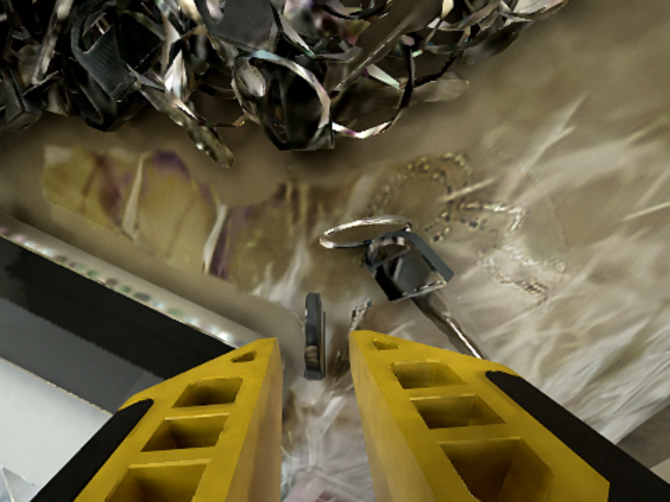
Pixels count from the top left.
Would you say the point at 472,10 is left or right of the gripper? right
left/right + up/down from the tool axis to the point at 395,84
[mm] 19 to the right; 65 up
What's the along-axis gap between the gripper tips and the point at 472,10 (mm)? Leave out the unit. 13
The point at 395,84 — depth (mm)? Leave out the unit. 80
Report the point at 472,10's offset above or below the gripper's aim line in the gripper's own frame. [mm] 79 up
